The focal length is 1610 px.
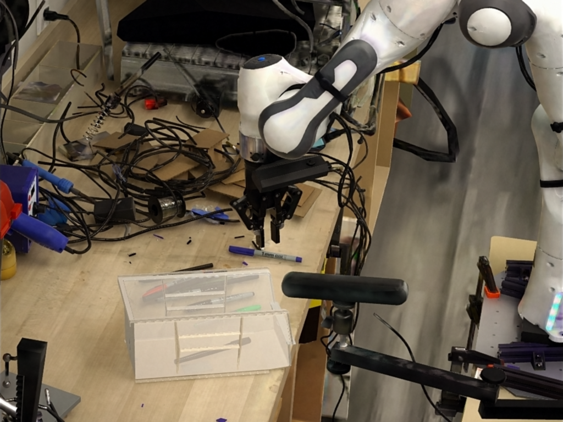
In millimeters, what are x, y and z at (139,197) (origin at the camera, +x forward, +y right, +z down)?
(3155, -277, -26)

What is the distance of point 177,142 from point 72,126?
231 mm

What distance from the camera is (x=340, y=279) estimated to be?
87.16 inches

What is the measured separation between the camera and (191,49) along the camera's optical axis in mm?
3576

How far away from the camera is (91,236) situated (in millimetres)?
3003

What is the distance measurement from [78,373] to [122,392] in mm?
88

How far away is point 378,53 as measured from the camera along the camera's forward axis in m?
2.581

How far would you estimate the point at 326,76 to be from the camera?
8.539 feet

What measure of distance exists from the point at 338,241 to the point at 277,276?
354 mm

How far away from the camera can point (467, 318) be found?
4.656 m

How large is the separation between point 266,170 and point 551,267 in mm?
517

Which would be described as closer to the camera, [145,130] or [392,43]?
[392,43]

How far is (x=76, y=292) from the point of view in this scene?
2862mm

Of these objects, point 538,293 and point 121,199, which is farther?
point 121,199

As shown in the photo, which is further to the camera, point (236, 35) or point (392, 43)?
point (236, 35)

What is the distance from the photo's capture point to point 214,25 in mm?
3560

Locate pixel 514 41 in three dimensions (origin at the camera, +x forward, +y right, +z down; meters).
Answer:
(2.498, 0.361, -0.263)
